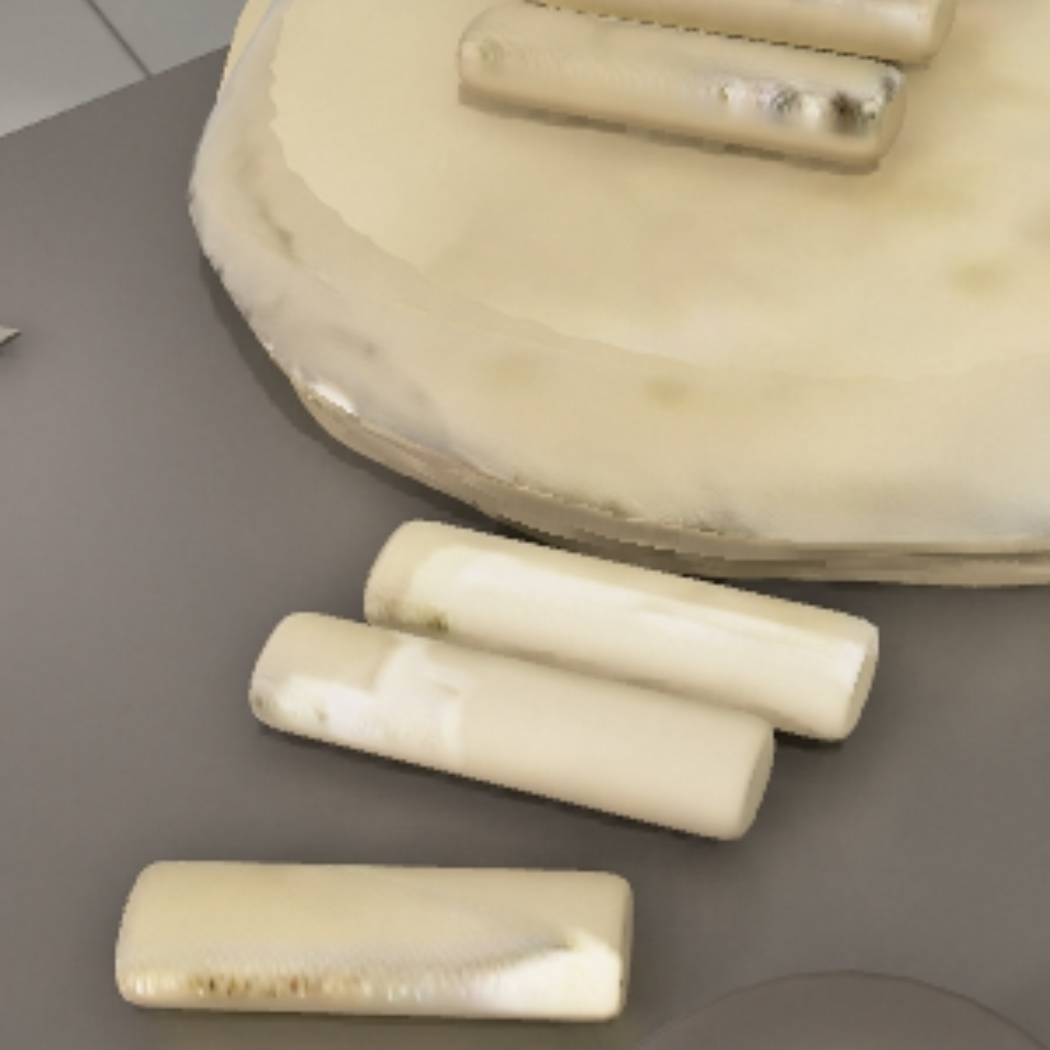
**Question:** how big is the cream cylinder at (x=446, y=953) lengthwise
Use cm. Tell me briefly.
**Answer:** The estimated length of the cream cylinder at (x=446, y=953) is 7.2 cm.

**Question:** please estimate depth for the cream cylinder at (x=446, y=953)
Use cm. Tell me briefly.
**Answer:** The range from the camera to the cream cylinder at (x=446, y=953) is 27.1 cm.

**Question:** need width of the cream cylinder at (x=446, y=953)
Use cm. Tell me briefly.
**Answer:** A grasp on the cream cylinder at (x=446, y=953) requires a jaw opening of about 2.1 cm.

